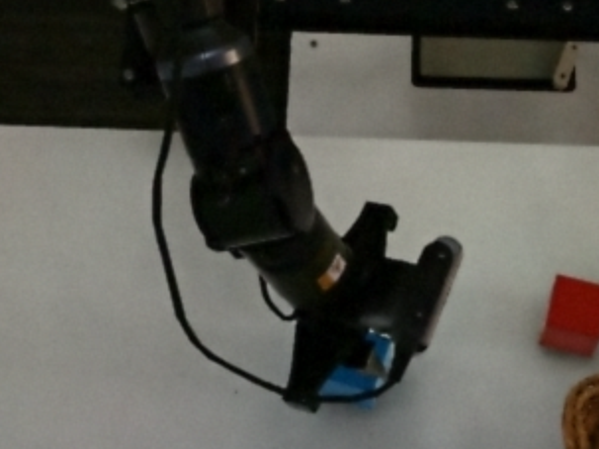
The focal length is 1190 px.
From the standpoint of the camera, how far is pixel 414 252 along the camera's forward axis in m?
1.066

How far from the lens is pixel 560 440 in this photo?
3.221 feet

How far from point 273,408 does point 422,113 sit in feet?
1.796

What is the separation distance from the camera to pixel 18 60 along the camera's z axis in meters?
2.082

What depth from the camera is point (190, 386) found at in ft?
3.354

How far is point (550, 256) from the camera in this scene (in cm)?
105.7

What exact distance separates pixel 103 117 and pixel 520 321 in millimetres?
1147

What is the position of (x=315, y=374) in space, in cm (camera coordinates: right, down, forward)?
(1.1, 10.6, 84.1)

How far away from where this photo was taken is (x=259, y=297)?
3.461 feet

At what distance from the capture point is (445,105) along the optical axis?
144.5cm

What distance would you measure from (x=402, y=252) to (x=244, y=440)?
0.714 feet

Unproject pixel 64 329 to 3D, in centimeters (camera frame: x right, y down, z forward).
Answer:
(-19.8, 9.0, 105.2)

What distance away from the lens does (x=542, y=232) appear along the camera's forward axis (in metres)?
1.068
